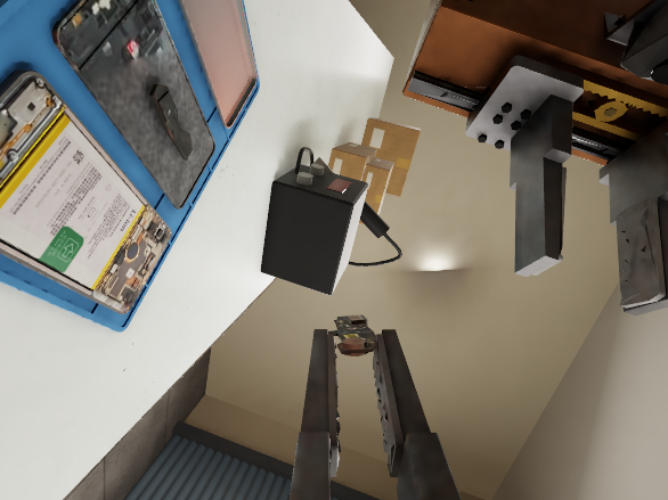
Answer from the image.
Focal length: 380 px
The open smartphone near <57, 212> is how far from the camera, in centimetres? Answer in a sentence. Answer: Measured from the camera, the open smartphone near <57, 212> is 19.1cm away.
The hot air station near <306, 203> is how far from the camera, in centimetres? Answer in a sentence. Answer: Measured from the camera, the hot air station near <306, 203> is 54.0cm away.
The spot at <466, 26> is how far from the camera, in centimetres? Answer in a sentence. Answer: Measured from the camera, the spot at <466, 26> is 14.4cm away.
